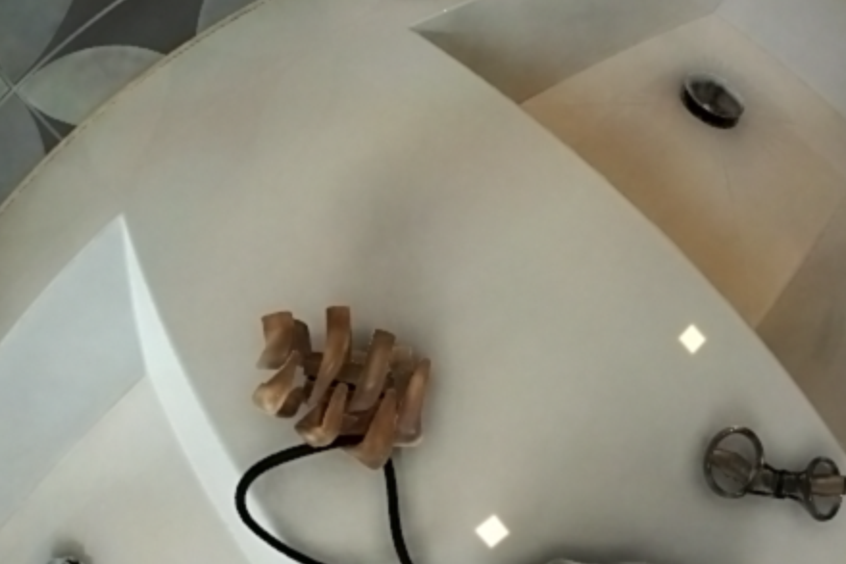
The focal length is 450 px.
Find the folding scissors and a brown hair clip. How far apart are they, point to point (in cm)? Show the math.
Folding scissors: pixel (756, 480), depth ≈ 13.8 cm
Brown hair clip: pixel (350, 393), depth ≈ 14.1 cm
Difference across the image ≈ 15.0 cm
Depth difference = 14.1 - 13.8 = 0.3 cm
Distance = √(difference across the image² + depth difference²) = √(15.0² + 0.3²) = 15.0 cm
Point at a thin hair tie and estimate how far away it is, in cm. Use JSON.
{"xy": [391, 482], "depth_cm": 14.3}
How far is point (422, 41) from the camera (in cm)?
22.1
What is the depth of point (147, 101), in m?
0.218
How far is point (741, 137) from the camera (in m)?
0.362
